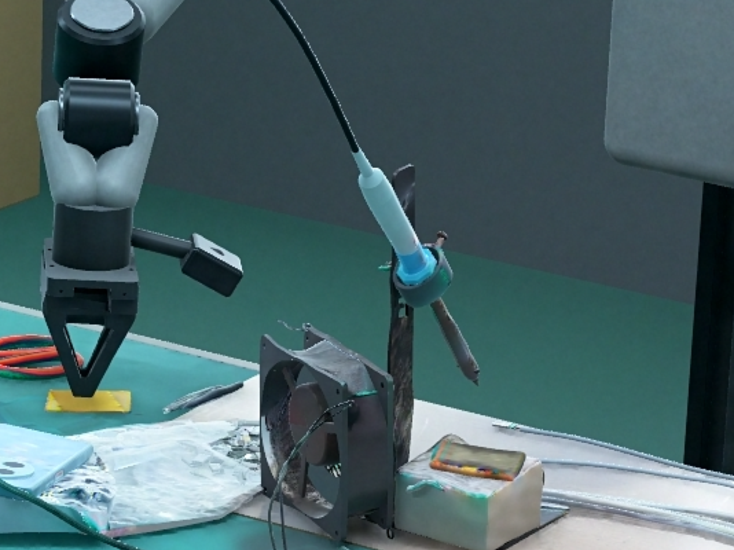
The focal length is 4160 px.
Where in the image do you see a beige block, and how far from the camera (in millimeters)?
(499, 517), 2775 millimeters

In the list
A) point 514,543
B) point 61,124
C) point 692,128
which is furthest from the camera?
point 692,128

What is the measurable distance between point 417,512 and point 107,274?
327 millimetres

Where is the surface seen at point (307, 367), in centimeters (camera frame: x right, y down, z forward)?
(-4.0, 6.2, 279.0)

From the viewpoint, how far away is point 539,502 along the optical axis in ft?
9.254

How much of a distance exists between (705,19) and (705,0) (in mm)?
15

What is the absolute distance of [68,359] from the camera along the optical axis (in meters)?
3.012

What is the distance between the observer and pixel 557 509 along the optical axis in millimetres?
2868

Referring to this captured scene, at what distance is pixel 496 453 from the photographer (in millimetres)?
2807

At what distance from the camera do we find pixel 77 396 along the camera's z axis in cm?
302.8

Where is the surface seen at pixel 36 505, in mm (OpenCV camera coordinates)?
(-220, 153, 2772)

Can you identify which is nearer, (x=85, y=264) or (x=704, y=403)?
(x=85, y=264)

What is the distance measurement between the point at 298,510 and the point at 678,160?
0.617 metres

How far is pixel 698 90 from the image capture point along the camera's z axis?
10.806 ft

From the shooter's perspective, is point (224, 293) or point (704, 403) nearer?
point (224, 293)

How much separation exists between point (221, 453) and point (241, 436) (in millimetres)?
50

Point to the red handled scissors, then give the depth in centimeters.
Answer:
(0, 366), 309.0 centimeters

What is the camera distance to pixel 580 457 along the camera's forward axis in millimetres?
2978

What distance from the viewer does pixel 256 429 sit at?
9.757 feet
